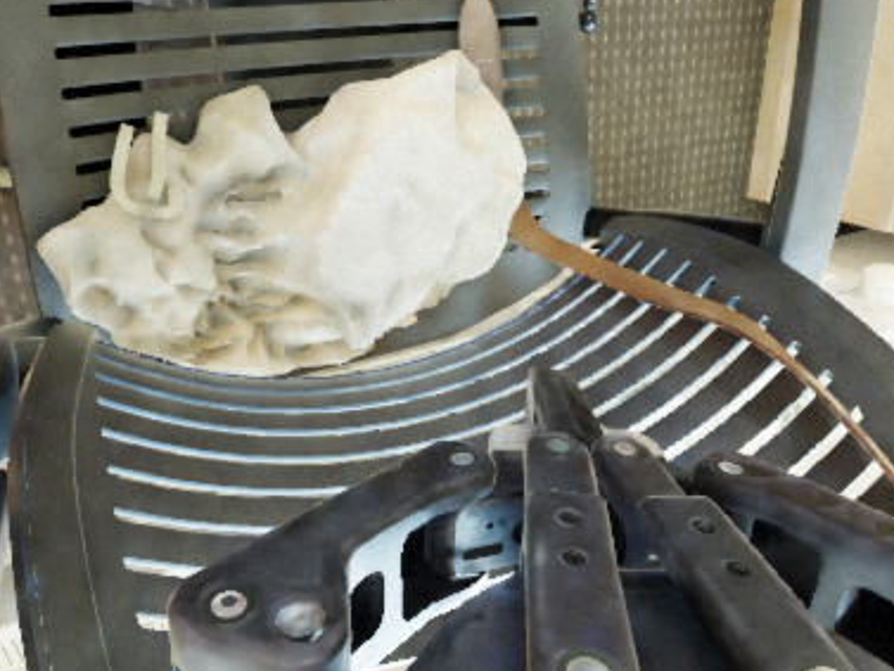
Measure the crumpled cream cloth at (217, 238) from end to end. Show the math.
Real size ≈ 35.0 cm
Opposite edges: (50, 269), (521, 183)
Apparent size = √((521 − 50)² + (269 − 183)²) = 479 px
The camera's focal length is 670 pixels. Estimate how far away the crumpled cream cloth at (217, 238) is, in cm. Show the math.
Distance = focal length × real size ÷ apparent size = 670 × 35.0 ÷ 479 = 49.0 cm
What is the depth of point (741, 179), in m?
1.312
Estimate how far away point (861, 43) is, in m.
0.420
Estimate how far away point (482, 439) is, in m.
0.423
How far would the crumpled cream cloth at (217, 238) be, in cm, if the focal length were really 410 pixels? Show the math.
Distance = focal length × real size ÷ apparent size = 410 × 35.0 ÷ 479 = 30.0 cm
